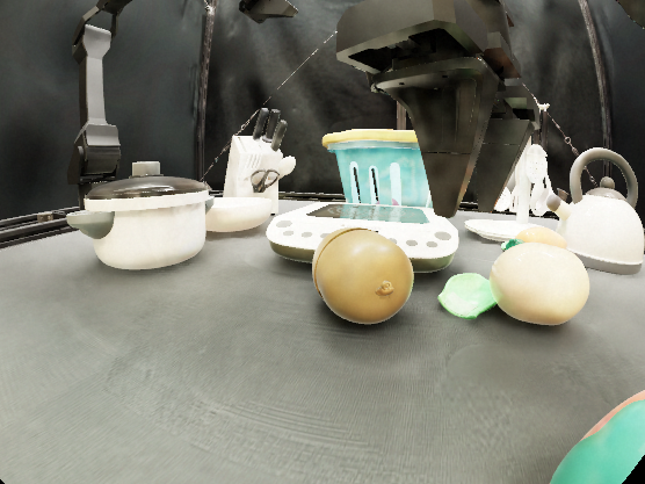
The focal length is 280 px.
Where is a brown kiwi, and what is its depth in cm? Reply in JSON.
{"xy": [357, 286], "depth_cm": 11.1}
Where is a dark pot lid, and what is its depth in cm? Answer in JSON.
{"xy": [142, 185], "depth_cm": 17.4}
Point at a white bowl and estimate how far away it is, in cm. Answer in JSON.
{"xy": [248, 214], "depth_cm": 30.5}
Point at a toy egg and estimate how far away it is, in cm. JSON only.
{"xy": [521, 290], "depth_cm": 10.5}
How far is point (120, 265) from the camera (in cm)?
17.6
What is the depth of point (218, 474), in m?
0.048
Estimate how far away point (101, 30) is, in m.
0.342
